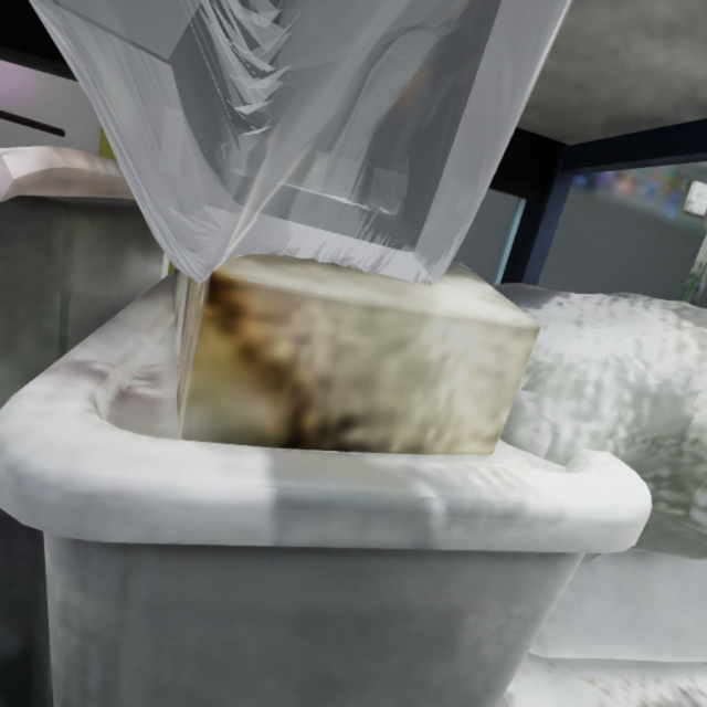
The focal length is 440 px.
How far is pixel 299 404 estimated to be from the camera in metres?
0.171

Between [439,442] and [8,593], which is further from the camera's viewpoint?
[8,593]

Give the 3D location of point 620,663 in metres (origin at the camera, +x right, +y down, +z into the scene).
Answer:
(0.210, 0.243, 0.343)

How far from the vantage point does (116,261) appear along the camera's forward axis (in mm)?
285

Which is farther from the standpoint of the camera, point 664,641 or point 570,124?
point 570,124

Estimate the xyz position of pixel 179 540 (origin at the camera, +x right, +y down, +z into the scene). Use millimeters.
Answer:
(-52, 56, 131)

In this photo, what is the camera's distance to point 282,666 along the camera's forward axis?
0.593 ft

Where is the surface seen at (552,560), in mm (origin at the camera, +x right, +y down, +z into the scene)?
(87, 91, 191)

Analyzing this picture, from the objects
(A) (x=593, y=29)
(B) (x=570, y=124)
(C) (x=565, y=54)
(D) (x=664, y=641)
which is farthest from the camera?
(B) (x=570, y=124)

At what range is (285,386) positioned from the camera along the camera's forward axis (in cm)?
16.7

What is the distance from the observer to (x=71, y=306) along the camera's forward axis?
22.7 cm

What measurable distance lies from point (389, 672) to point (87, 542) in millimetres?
143

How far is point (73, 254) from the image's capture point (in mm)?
219

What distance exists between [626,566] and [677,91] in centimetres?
55.8

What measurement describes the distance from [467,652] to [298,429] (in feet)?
0.445

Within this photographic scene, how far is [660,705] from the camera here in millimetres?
315

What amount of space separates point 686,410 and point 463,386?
136 millimetres

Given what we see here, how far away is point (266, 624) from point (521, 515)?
10.6 centimetres

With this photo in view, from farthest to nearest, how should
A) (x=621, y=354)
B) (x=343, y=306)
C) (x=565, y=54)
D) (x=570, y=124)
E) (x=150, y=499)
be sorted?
(x=570, y=124) > (x=565, y=54) > (x=621, y=354) > (x=343, y=306) > (x=150, y=499)

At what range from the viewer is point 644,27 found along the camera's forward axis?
1.382ft

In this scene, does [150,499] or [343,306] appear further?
[343,306]

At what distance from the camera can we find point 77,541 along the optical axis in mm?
143

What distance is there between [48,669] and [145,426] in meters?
0.249
